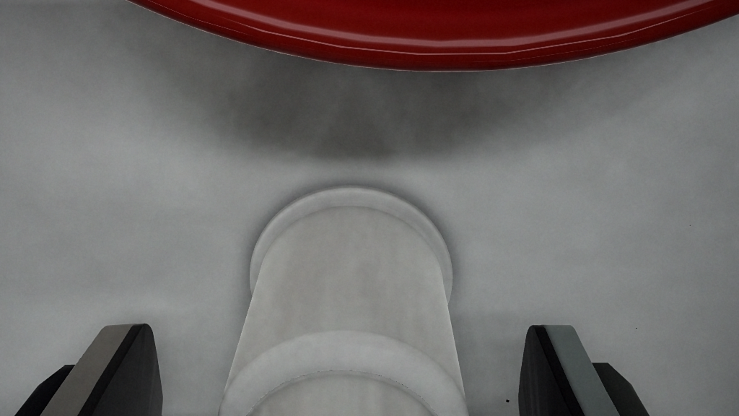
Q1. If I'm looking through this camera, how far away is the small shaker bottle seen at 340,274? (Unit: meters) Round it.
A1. About 0.10 meters.

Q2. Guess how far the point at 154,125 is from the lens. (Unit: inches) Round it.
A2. Estimated at 5 inches.

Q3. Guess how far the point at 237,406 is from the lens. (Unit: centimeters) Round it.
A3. The depth is 9 centimeters.

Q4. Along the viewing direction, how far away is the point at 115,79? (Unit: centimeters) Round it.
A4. It's about 12 centimeters away.

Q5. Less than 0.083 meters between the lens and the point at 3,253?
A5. Nope.

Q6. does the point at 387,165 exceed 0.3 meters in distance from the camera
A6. Nope.

